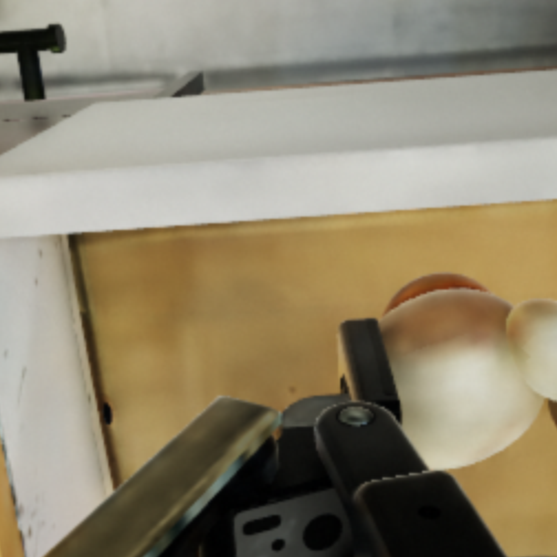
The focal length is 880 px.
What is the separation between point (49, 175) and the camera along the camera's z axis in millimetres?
170

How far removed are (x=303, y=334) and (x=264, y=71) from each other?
460mm

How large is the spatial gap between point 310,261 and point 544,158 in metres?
0.10

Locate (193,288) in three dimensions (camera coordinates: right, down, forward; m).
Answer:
(-0.025, 0.003, 0.257)

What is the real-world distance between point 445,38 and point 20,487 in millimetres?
567

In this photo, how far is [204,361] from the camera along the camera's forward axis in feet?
0.87

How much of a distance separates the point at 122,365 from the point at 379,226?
8.5cm

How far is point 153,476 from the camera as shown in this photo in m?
0.11

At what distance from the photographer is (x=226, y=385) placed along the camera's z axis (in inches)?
10.51

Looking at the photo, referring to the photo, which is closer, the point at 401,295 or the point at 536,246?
the point at 401,295

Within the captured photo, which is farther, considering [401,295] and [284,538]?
[401,295]

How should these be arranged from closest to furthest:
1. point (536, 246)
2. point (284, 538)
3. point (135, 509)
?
point (135, 509) < point (284, 538) < point (536, 246)

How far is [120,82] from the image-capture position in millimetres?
690

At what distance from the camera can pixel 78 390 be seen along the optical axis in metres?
0.25

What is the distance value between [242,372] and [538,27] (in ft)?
1.67

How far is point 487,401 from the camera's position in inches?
5.94

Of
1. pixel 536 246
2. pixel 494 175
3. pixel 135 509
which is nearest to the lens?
pixel 135 509

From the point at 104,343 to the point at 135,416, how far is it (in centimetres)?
2.6

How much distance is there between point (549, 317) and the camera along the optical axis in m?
0.15

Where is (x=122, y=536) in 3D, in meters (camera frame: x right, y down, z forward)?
(-0.017, 0.028, 0.096)

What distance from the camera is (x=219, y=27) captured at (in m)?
0.68

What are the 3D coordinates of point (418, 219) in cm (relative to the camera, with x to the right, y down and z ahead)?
(4.0, -1.7, 25.2)

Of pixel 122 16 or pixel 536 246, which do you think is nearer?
pixel 536 246
